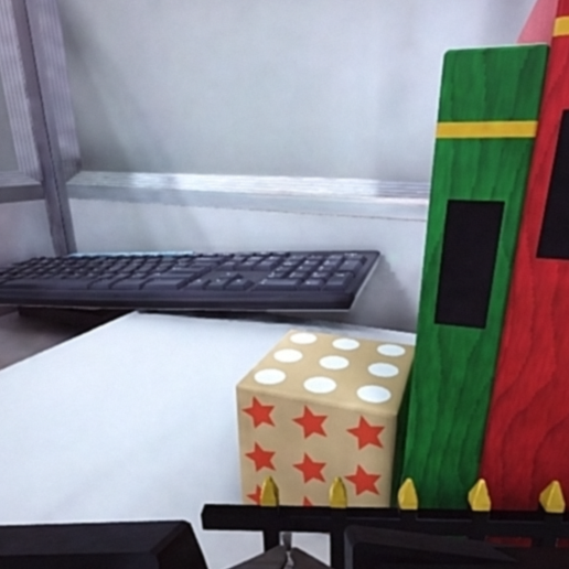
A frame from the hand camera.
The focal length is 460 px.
Does the camera see pixel x=136, y=494 at a greater distance than pixel x=422, y=143? -> no
Taking 60 centimetres as the threshold, is the black keyboard at pixel x=294, y=270 beyond it from the camera? -> no
What's nearer the camera in this picture, pixel x=238, y=469 or pixel x=206, y=236? -> pixel x=238, y=469
By how much does the camera's distance to pixel x=88, y=132 exceed its distance to pixel x=510, y=33 (cm)? Digits only. -> 21.3
Estimate depth: pixel x=564, y=54. (in cm) Digits only. -> 9.1
What is the true 3D distance from the black keyboard at pixel x=294, y=270 to pixel x=510, y=33 (cm)? Digits only. -> 25.5
